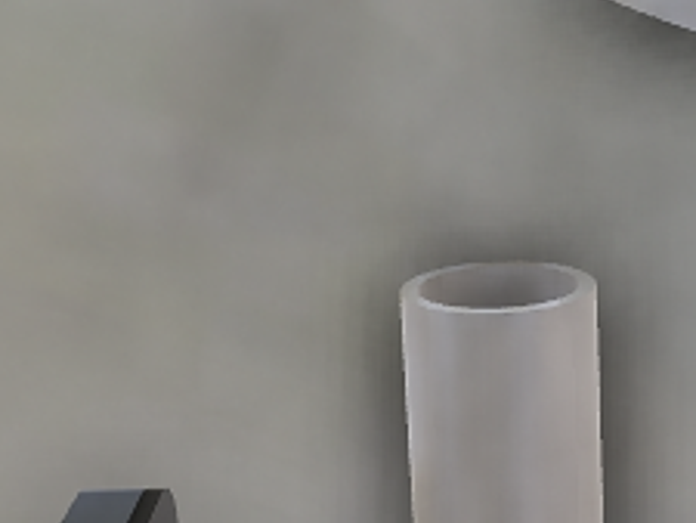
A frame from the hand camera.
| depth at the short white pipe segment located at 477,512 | 182 mm |
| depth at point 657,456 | 199 mm |
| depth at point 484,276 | 193 mm |
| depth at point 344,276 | 195 mm |
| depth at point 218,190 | 194 mm |
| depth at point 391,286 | 195 mm |
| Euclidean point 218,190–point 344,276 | 15 mm |
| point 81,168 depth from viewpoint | 194 mm |
